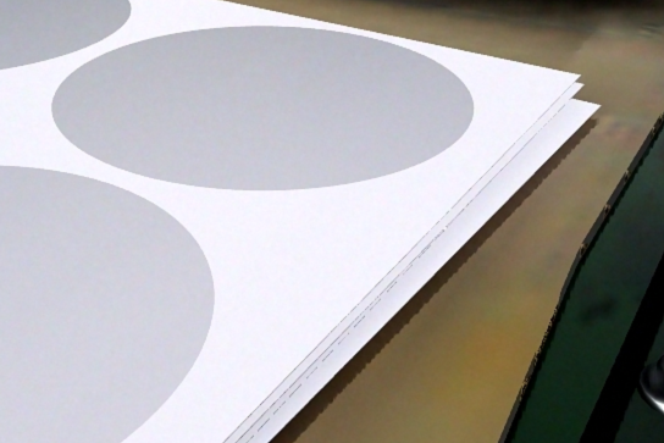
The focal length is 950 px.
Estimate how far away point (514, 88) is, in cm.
19.8
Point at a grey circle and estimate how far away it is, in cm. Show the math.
Location: (222, 136)
Opposite edges: (51, 108), (473, 108)
Span in pixels = 473 - 51 = 422 px
Physical span ≈ 8.2 cm
Distance from the camera = focal length × physical span / span in pixels = 950 × 8.2 / 422 = 18.5 cm
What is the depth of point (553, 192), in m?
0.174
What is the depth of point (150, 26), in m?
0.227
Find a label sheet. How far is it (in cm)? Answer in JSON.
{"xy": [278, 289], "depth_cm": 13.1}
